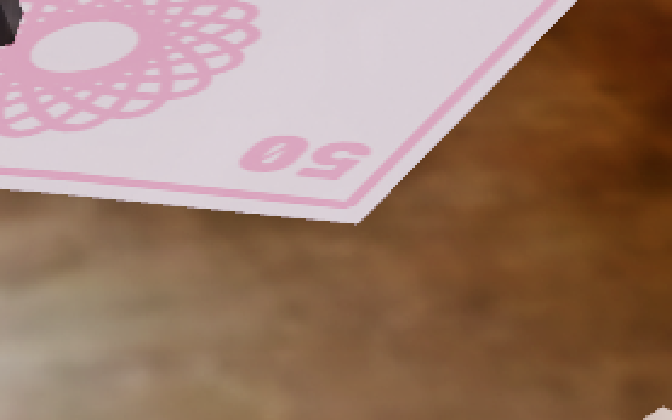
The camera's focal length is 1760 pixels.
### Checking: how far is pixel (122, 13) from my camera right now in mm?
259

### Give me the depth of pixel (311, 163). Use mm.
237

### What's the distance to pixel (202, 193) from the camera position in mm?
230

### how far away is pixel (403, 154) from the camera in this shot
Use mm.
242

### What's the range from the camera to pixel (32, 183) in mm?
227

### Camera-to-pixel (314, 129) range in mm?
243

### Pixel (217, 61) and pixel (202, 193): distance in mm?
30

### What's the depth to pixel (217, 61) in mm?
253

